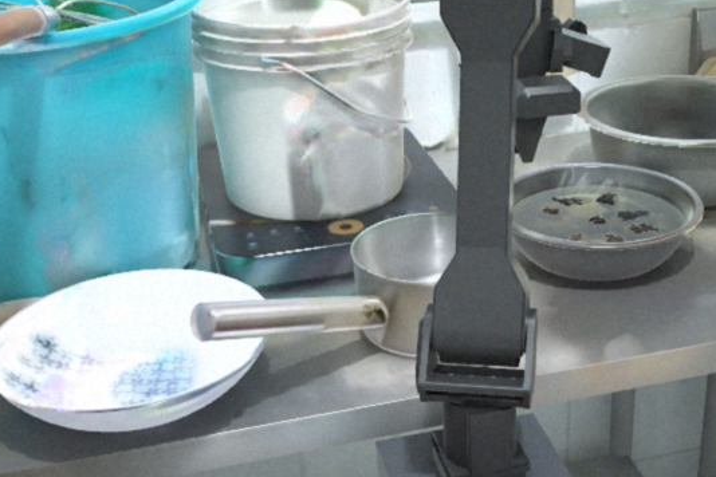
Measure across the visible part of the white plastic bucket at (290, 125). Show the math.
Actual size ≈ 21.6 cm
Edge pixels: (209, 102), (404, 94)
Apparent size = √((404 − 209)² + (102 − 94)²) = 195 px
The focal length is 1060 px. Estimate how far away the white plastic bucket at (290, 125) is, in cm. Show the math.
Depth = focal length × actual size / apparent size = 1060 × 21.6 / 195 = 117.4 cm
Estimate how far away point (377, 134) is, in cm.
117.0
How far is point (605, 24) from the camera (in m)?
1.499
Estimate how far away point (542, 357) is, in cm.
100.3
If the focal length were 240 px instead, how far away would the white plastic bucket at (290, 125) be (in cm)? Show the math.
Depth = focal length × actual size / apparent size = 240 × 21.6 / 195 = 26.6 cm
